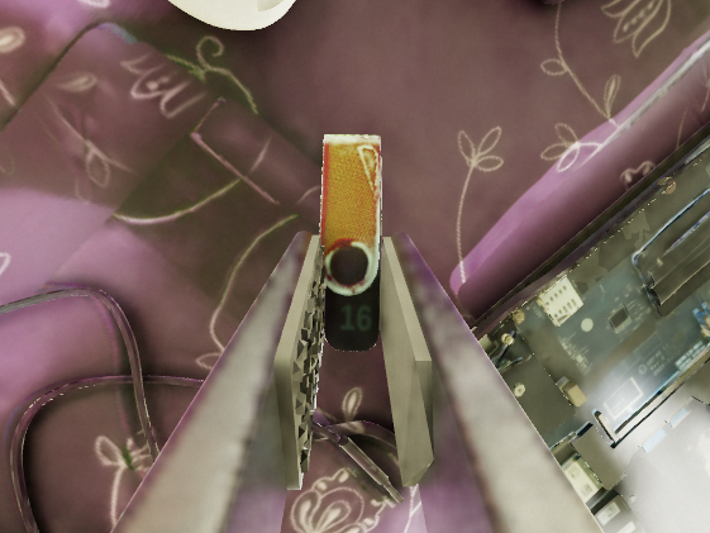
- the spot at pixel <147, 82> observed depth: 134 millimetres
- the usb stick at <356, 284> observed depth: 92 millimetres
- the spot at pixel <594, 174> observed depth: 168 millimetres
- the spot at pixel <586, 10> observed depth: 161 millimetres
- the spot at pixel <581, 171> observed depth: 167 millimetres
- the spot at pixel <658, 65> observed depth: 169 millimetres
